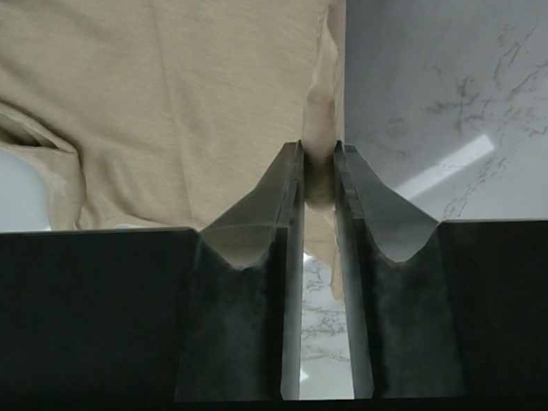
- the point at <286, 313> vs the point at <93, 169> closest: The point at <286, 313>.
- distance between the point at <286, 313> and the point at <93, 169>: 253mm.
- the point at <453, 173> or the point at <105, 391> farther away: The point at <453, 173>.
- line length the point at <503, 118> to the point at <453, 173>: 41mm.
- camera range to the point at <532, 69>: 271mm.
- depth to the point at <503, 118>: 287mm.
